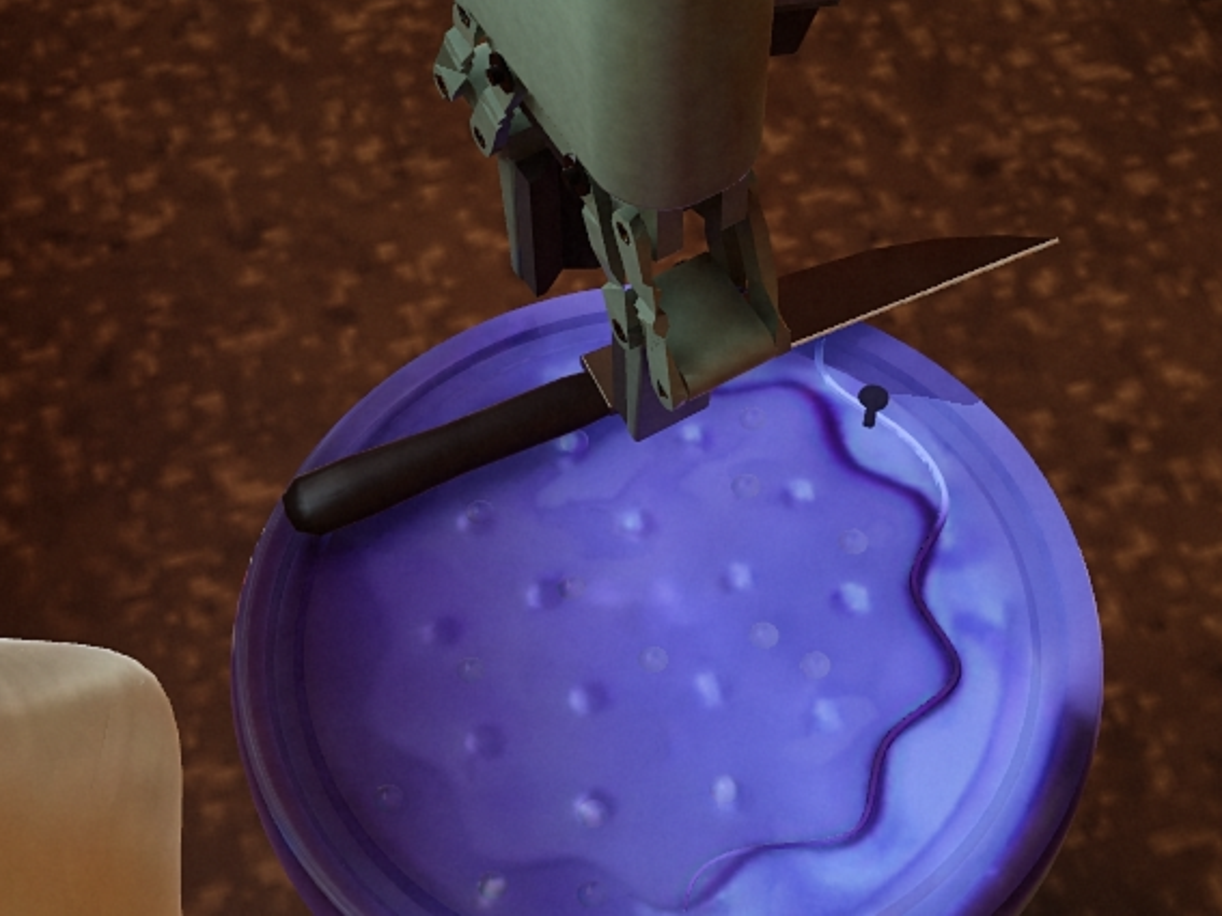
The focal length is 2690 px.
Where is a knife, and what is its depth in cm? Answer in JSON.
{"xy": [330, 501], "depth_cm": 72.2}
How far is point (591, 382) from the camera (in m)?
0.745
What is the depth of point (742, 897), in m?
0.675
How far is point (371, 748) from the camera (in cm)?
70.0
